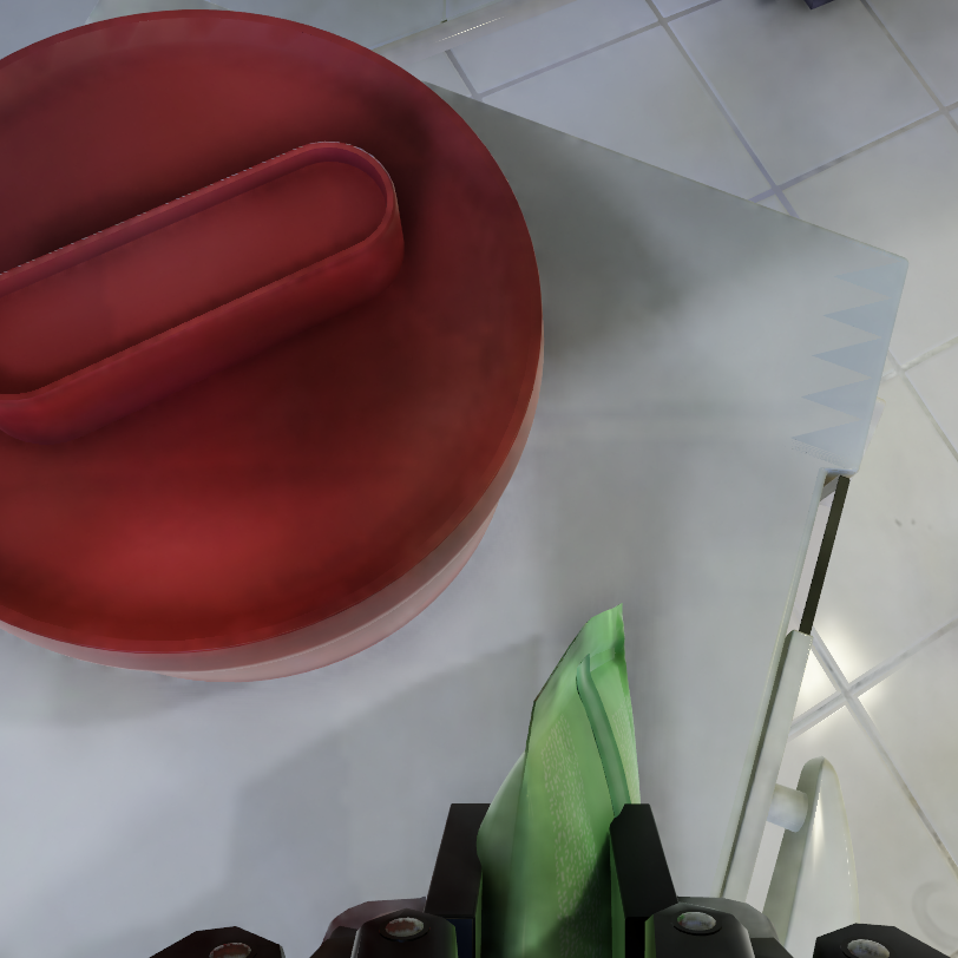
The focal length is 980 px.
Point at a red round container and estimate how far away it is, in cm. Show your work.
Position in the image: (314, 325)
Edge pixels: (241, 12), (241, 681)
Apparent size = 681 - 12 = 669 px
True size ≈ 12.2 cm
Depth = focal length · true size / apparent size = 980 · 12.2 / 669 = 17.9 cm
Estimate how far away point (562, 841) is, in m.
0.132
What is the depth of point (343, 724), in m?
0.208
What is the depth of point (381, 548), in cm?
16.1
